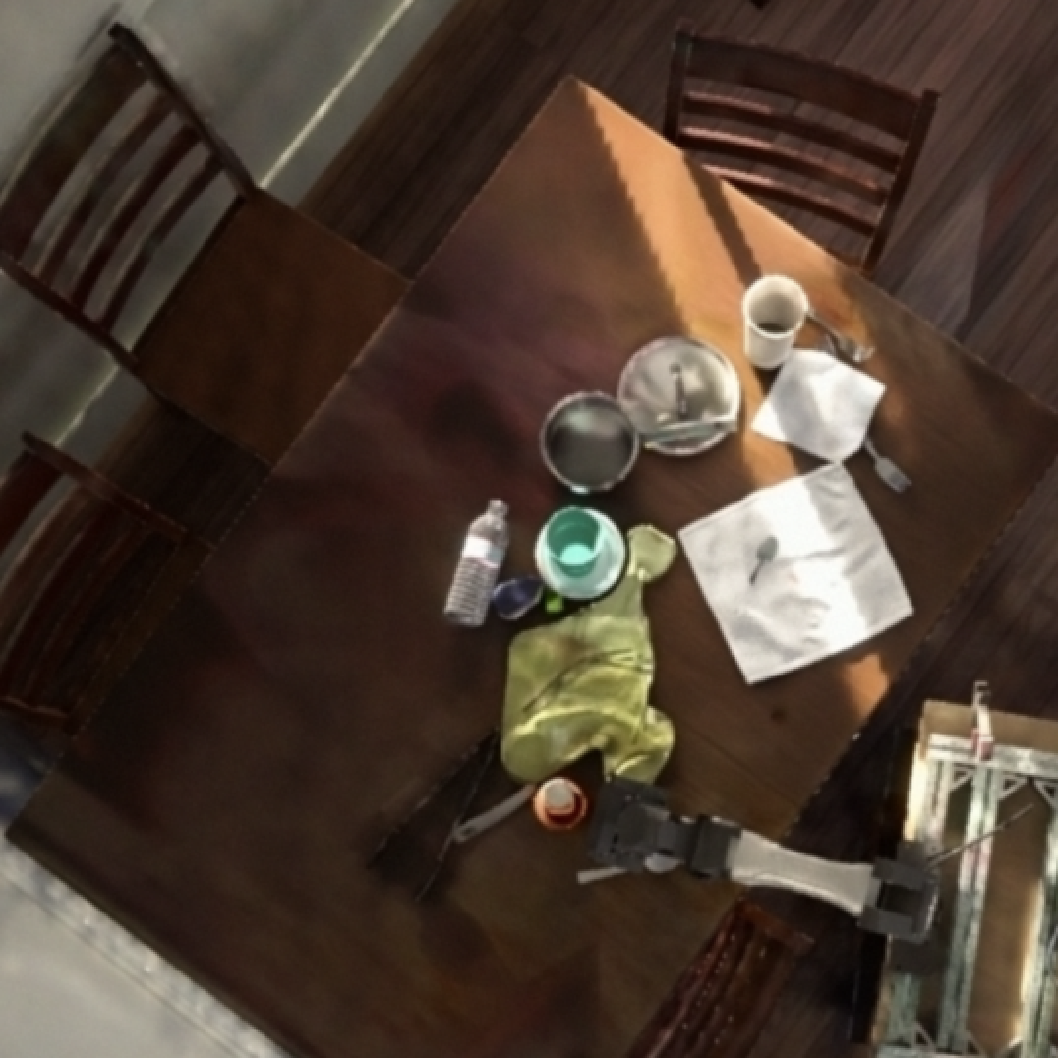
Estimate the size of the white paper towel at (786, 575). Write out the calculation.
Real size ≈ 29.1 cm
Edges: (712, 608), (881, 534)
Size in pixels = √((881 - 712)² + (608 - 534)²) = 184 px
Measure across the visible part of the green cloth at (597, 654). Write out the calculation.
Real size ≈ 22.2 cm
Edges: (509, 654), (652, 655)
Size in pixels = √((652 - 509)² + (655 - 654)²) = 143 px
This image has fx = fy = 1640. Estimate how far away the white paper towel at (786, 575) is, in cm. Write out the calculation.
Depth = focal length · real size / size in pixels = 1640 · 29.1 / 184 = 259.4 cm
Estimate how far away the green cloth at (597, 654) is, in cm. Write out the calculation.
Depth = focal length · real size / size in pixels = 1640 · 22.2 / 143 = 254.6 cm
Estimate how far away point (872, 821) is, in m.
3.280
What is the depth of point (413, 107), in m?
3.453
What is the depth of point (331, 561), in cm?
258.2
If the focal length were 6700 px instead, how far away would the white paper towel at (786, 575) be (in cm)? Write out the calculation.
Depth = focal length · real size / size in pixels = 6700 · 29.1 / 184 = 1059.6 cm
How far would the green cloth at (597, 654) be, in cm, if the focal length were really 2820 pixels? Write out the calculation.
Depth = focal length · real size / size in pixels = 2820 · 22.2 / 143 = 437.8 cm
